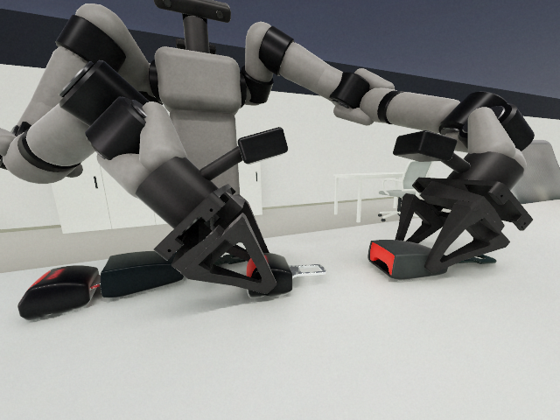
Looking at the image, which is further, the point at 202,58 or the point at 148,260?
the point at 202,58

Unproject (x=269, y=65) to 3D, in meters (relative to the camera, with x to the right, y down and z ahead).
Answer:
(-0.026, -0.370, 0.533)

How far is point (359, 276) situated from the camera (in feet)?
0.80

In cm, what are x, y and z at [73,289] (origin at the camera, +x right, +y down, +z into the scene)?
(-19.1, 7.3, 19.2)

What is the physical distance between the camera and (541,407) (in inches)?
4.33

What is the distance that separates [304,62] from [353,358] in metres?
0.59

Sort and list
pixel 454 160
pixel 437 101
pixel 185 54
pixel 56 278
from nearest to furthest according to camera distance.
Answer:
pixel 56 278
pixel 454 160
pixel 437 101
pixel 185 54

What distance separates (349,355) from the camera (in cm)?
14.3

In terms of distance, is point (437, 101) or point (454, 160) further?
point (437, 101)

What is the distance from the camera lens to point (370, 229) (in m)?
0.42

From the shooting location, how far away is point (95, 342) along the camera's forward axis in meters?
0.16

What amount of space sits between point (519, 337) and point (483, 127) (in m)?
0.22

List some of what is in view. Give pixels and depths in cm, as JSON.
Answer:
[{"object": "black buckle extender", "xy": [286, 276], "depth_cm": 20.6}, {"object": "black seat belt buckle", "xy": [406, 266], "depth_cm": 22.7}]

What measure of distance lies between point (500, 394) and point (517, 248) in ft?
1.01

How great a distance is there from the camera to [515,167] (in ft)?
0.72

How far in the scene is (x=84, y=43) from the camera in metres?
0.37

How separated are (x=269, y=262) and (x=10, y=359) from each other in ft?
0.65

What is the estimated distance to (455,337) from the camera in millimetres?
156
